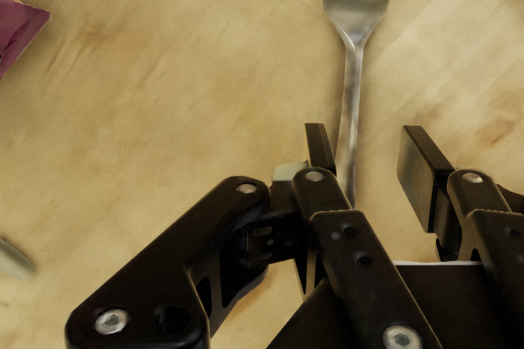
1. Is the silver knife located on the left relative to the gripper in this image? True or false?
True.
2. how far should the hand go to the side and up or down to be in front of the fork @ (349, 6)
Left by 0.1in, then up by 1.8in.
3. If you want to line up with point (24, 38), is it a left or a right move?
Left.
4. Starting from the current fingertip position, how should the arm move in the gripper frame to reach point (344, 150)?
Left by 0.1in, then down by 0.5in, then forward by 1.0in.
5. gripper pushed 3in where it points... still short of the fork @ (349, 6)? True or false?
False.
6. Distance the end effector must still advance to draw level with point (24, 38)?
0.4in.
